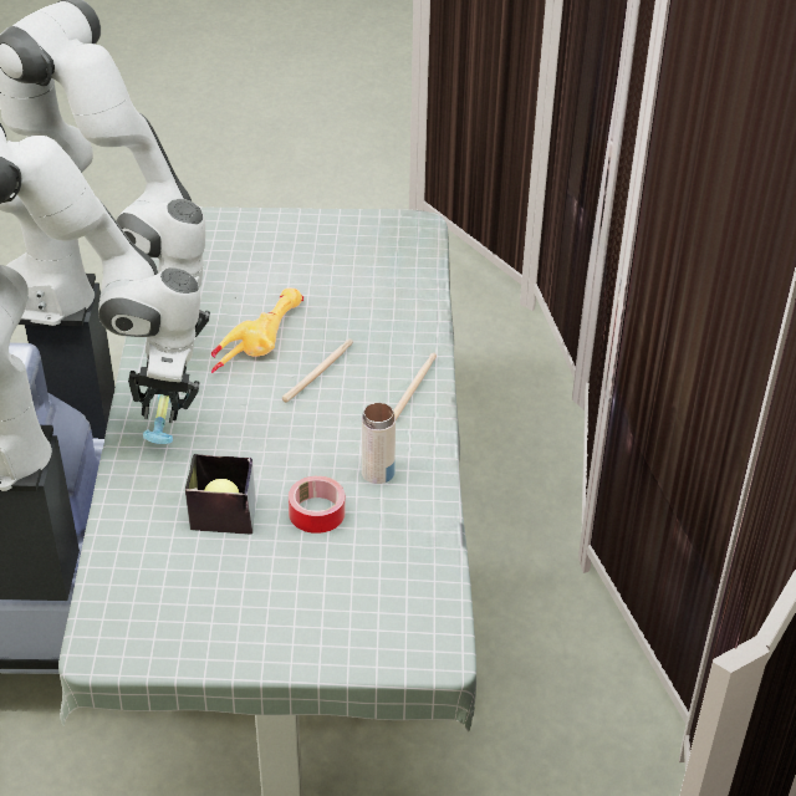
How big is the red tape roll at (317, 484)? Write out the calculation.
True span ≈ 10.4 cm
Edges: (288, 504), (345, 504)
Apparent span = 345 - 288 = 57 px
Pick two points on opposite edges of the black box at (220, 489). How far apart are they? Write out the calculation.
True span ≈ 13.9 cm
Edges: (218, 532), (223, 456)
Apparent span = √((223 - 218)² + (532 - 456)²) = 76 px
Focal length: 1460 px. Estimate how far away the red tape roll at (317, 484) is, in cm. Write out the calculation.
Depth = focal length × true span / apparent span = 1460 × 10.4 / 57 = 266.4 cm
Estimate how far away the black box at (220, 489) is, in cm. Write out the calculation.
Depth = focal length × true span / apparent span = 1460 × 13.9 / 76 = 267.0 cm
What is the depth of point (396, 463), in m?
2.825
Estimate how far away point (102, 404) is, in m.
3.309
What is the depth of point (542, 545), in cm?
365.9
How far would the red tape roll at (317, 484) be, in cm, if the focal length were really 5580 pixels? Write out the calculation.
Depth = focal length × true span / apparent span = 5580 × 10.4 / 57 = 1018.1 cm
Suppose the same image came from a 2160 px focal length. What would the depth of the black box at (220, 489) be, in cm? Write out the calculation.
Depth = focal length × true span / apparent span = 2160 × 13.9 / 76 = 395.1 cm
